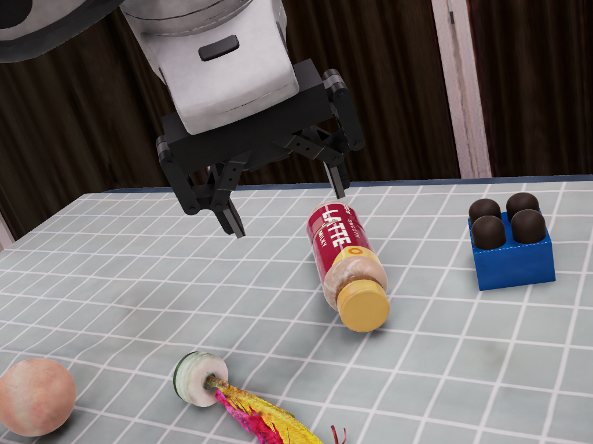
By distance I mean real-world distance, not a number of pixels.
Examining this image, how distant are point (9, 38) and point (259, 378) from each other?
32.6 cm

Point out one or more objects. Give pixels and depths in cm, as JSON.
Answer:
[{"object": "toy block", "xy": [518, 247], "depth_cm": 54.0}, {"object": "pinkish ovoid", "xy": [34, 390], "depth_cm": 52.0}]

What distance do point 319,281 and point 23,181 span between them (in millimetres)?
821

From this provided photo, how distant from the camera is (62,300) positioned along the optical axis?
756 millimetres

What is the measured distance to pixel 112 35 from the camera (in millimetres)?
1112

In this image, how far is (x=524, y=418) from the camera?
1.409ft

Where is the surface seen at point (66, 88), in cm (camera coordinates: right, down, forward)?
(-39.9, -23.2, 116.3)

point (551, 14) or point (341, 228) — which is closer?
point (341, 228)

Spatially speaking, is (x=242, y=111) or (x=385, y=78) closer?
(x=242, y=111)

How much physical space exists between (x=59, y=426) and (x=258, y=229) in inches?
12.68

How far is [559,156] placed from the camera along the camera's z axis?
3.458ft

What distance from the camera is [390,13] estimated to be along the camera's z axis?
102.8cm

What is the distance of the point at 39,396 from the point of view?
52.0cm

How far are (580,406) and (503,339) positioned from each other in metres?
0.09

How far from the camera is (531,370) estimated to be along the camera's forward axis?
18.48 inches

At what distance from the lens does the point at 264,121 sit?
366mm

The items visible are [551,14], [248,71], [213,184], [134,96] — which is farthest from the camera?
[134,96]

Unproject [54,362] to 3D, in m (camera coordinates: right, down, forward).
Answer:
(-0.199, 0.115, 0.549)
